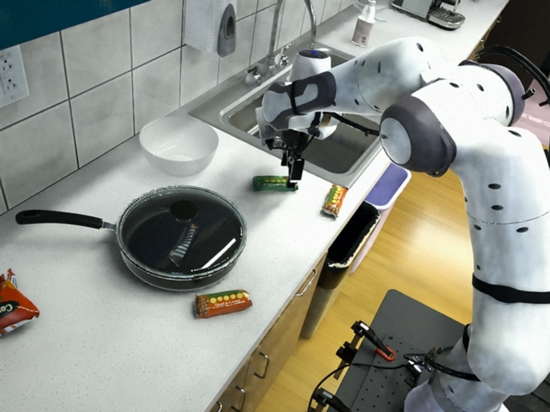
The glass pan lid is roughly 1 foot across.
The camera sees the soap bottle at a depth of 7 feet.
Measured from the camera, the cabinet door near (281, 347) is 5 feet away.
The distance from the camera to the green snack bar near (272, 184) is 4 feet.
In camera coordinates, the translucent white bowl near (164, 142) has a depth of 4 feet.
